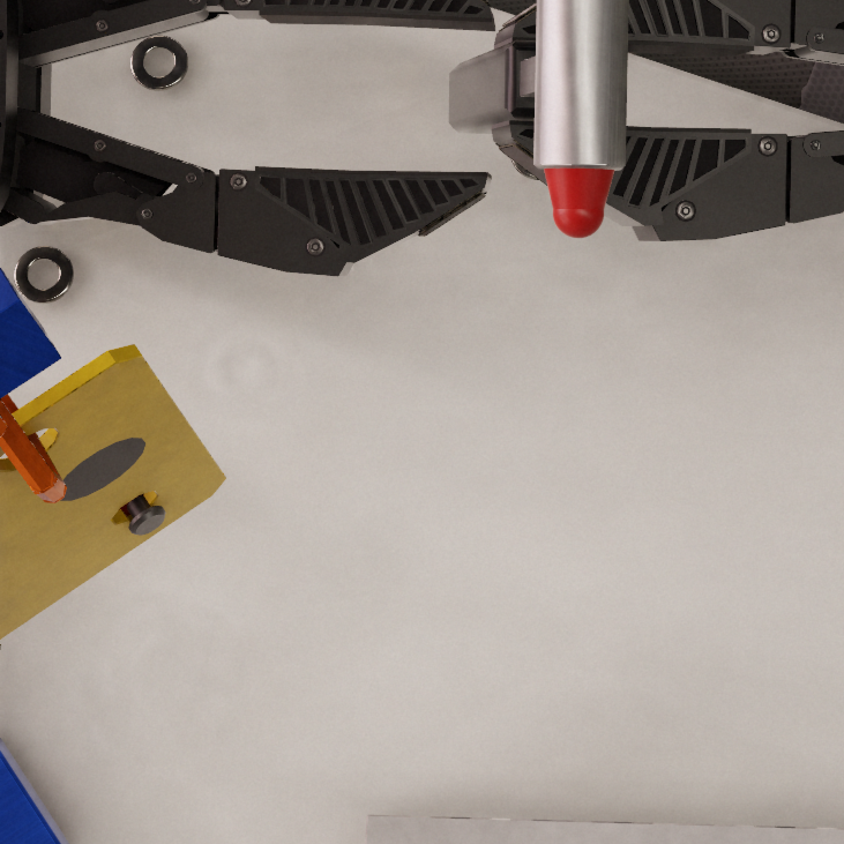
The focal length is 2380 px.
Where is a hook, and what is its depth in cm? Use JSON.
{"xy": [34, 464], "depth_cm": 53.1}
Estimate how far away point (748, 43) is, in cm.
61.9
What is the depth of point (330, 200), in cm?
65.7
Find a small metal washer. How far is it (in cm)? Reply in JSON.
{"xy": [157, 42], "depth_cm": 81.9}
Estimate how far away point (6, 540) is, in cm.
61.1
